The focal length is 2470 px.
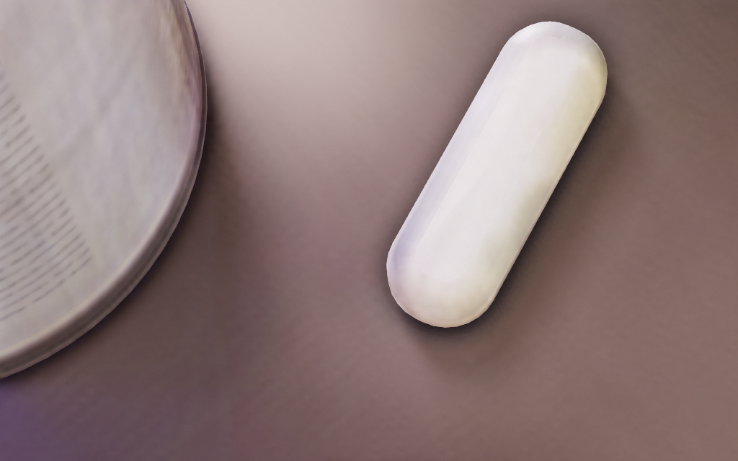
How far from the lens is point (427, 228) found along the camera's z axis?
1.622ft

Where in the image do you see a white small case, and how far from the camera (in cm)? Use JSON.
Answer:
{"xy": [487, 188], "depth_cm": 49.7}

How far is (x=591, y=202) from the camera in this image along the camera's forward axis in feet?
1.683

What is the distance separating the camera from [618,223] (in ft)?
1.677

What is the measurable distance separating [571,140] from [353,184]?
47 mm

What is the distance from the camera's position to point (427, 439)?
0.497 m

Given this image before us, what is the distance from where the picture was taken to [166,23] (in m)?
0.470

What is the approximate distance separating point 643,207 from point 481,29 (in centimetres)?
5.3

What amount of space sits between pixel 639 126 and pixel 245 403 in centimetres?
10.1

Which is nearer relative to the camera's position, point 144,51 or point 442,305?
point 144,51

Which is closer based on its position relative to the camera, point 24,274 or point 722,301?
point 24,274

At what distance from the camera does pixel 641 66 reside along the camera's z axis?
0.523 m

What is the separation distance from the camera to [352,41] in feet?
1.735

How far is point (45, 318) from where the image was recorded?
491mm

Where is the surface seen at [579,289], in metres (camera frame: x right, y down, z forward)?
(0.043, 0.012, 0.506)

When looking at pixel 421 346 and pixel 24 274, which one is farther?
pixel 421 346

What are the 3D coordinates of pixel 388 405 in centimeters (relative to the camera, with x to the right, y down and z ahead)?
(0.4, 3.6, 50.0)

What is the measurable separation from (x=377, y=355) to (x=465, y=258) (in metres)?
0.029
